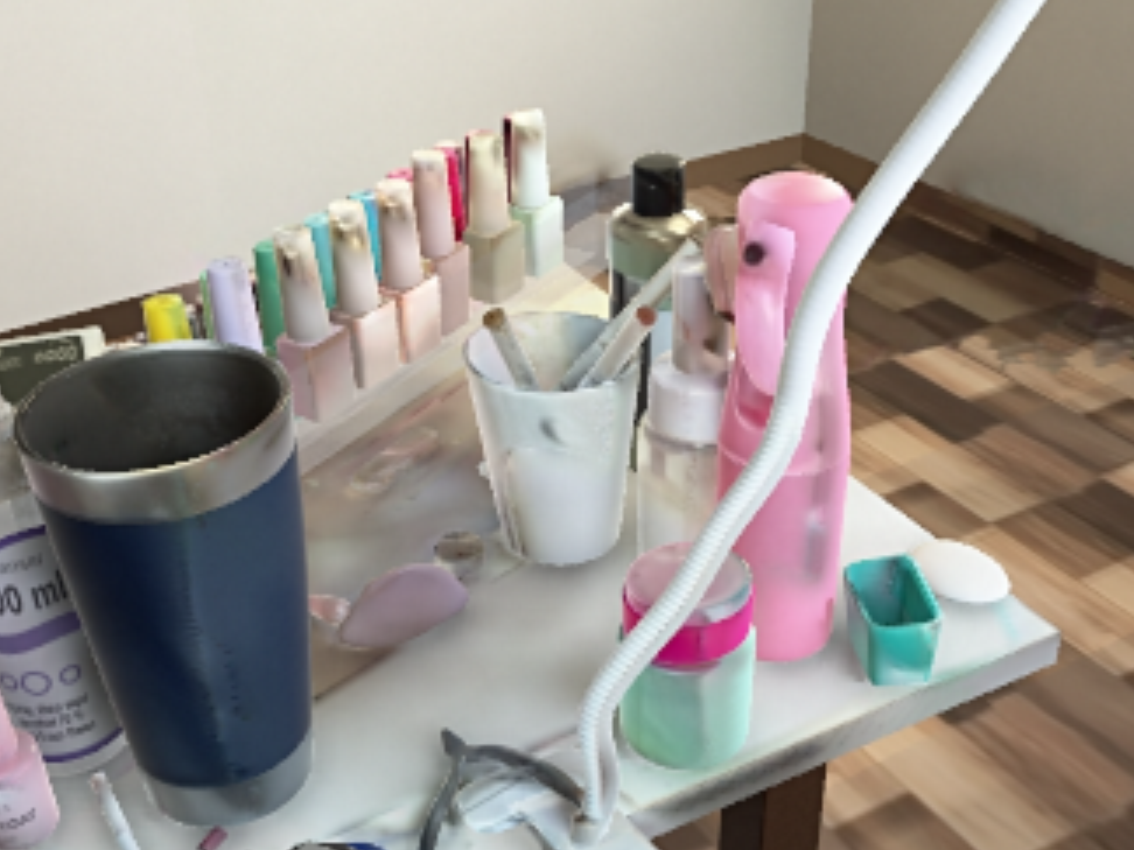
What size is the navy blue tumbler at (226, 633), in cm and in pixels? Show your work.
Physical span ≈ 18.2 cm
Edges: (130, 346), (283, 804)
Span in the image = √((283 - 130)² + (804 - 346)²) = 483 px
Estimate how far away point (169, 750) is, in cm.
49.0
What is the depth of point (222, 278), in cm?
50.3
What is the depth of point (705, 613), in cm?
49.5
